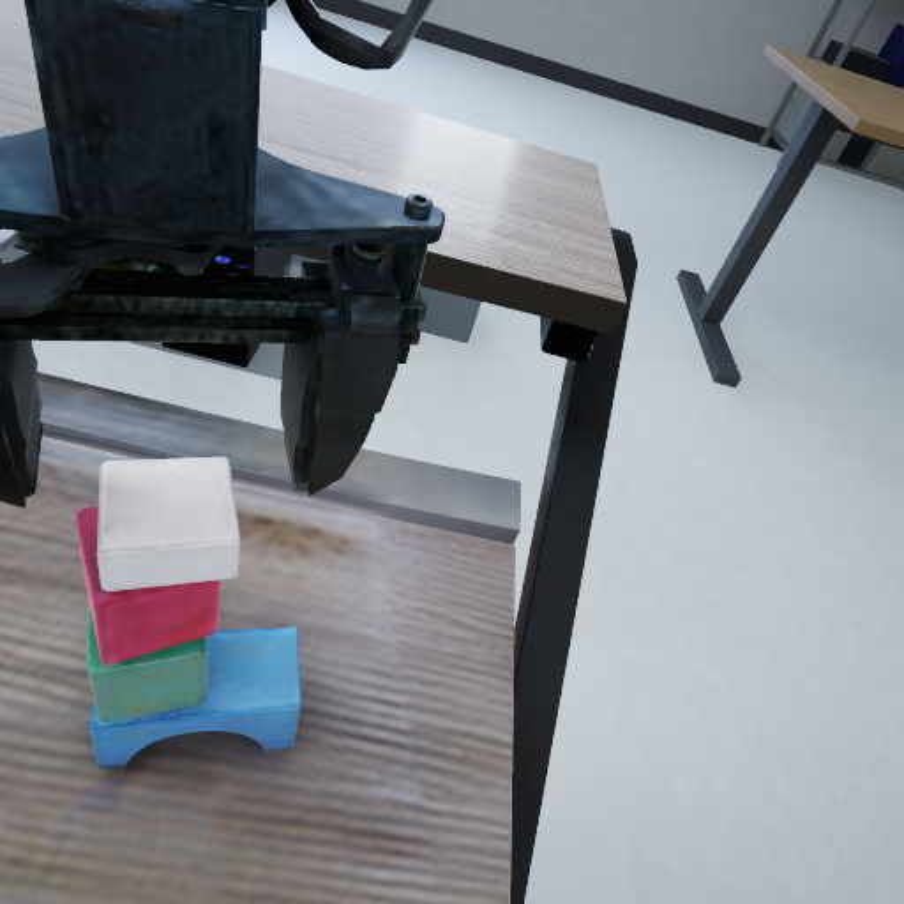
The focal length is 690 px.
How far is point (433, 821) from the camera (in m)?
0.227
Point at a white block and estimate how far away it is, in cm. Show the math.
Location: (152, 512)
Endpoints: (163, 459), (170, 584)
Size in pixels = √((170 - 163)² + (584 - 459)²) = 125 px
Real size ≈ 3.2 cm
Distance from the camera = focal length × real size / size in pixels = 690 × 3.2 / 125 = 17.7 cm
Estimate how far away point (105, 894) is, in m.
0.191
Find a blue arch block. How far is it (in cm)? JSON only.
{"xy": [241, 659], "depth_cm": 21.9}
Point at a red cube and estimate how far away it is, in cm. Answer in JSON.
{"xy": [175, 610], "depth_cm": 17.4}
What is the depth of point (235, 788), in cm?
21.9
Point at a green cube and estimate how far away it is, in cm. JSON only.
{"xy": [161, 668], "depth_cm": 18.5}
